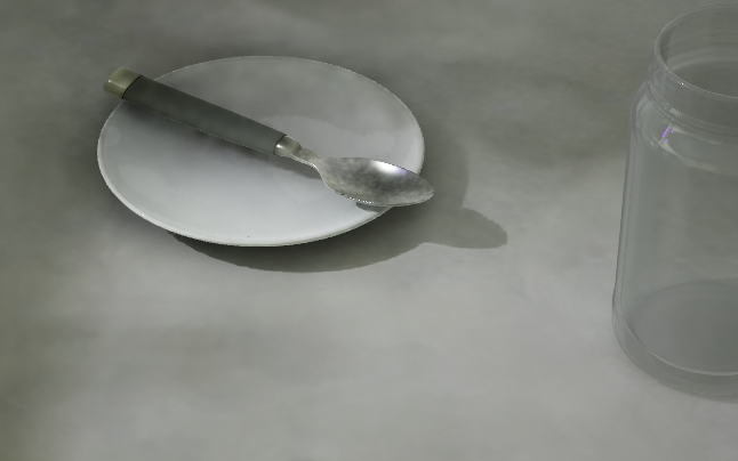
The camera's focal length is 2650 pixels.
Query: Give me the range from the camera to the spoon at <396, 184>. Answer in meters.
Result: 1.109 m.
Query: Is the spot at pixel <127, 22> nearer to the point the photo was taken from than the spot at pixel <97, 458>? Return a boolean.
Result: False
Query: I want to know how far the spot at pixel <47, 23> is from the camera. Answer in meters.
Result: 1.238 m.
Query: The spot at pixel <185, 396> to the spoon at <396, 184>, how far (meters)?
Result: 0.146 m.
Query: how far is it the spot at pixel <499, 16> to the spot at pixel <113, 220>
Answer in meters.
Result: 0.237 m.
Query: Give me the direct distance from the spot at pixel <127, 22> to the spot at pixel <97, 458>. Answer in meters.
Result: 0.307 m.
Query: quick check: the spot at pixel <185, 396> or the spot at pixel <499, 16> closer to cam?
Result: The spot at pixel <185, 396>.
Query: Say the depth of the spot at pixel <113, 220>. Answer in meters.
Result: 1.114 m.
